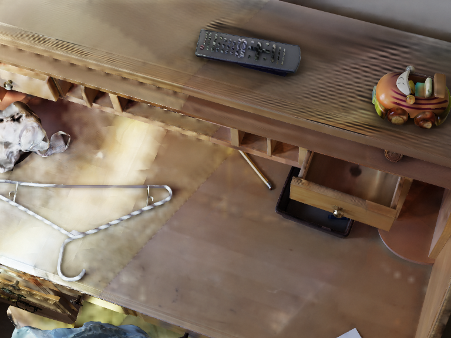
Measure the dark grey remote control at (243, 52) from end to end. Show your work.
True size ~ 19.2 cm
Endpoints: (197, 45), (300, 62)
Size in pixels = sqrt((300 - 197)**2 + (62 - 45)**2) = 104 px
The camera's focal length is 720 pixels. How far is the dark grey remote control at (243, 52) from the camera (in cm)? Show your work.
Depth = focal length * true size / size in pixels = 720 * 19.2 / 104 = 132.9 cm
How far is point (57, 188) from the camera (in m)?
1.682
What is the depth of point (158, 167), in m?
1.690
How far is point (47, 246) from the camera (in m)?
1.620
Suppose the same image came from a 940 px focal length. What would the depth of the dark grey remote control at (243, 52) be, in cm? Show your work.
Depth = focal length * true size / size in pixels = 940 * 19.2 / 104 = 173.5 cm
